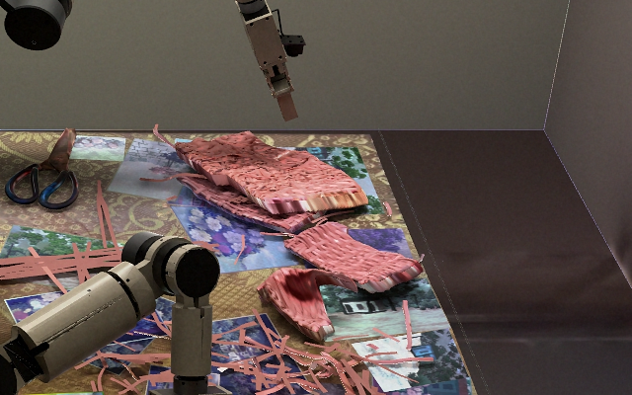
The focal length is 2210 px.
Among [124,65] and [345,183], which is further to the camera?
[124,65]

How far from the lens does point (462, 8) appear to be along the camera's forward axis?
4798 mm

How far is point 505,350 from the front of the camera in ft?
13.96

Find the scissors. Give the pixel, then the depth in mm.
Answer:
[67,136], 3238 mm

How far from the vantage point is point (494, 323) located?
432.7cm

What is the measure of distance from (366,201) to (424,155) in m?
1.70

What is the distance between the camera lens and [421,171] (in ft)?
15.72

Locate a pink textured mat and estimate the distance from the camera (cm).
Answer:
(356, 260), 303.1 cm

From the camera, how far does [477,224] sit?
15.197ft

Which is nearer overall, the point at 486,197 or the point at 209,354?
the point at 209,354

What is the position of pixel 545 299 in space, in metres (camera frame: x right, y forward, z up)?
(0.458, 4.420, -0.204)

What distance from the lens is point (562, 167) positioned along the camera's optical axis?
192.07 inches

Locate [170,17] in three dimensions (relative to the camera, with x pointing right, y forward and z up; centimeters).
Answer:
(-30.7, 466.7, 38.0)

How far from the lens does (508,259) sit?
4532 mm

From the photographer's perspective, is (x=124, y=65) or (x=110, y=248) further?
(x=124, y=65)

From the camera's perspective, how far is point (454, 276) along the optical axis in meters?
4.45

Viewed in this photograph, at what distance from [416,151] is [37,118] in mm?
829

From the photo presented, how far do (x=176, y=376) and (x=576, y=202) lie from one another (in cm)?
250.8

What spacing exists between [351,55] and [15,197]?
1.82m
